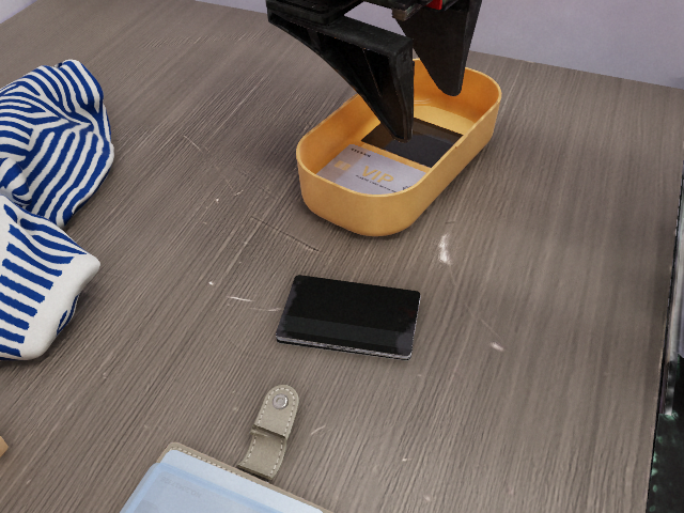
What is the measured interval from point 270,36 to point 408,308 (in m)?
0.395

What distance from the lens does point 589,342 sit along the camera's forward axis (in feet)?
1.410

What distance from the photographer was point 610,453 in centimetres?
37.7

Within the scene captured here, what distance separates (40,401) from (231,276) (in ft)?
0.469

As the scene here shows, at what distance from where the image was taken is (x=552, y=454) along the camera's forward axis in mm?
377

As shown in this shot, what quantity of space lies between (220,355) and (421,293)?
13.8cm

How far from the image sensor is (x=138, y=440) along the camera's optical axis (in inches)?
15.26

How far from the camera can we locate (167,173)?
557 mm

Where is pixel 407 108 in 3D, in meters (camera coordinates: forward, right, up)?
(0.441, 0.042, 0.095)

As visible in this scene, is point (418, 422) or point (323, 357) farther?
point (323, 357)

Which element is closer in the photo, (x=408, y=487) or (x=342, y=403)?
(x=408, y=487)

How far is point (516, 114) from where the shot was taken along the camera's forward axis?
60.7 centimetres

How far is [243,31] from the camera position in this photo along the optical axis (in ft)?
2.376

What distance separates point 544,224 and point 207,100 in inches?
12.73

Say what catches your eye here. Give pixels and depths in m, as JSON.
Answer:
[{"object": "black credit card", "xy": [394, 314], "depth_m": 0.441}]

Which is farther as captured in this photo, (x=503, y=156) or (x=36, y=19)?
(x=36, y=19)

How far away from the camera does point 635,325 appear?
0.439m

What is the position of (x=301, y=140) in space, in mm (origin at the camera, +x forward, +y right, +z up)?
(510, -30, 86)
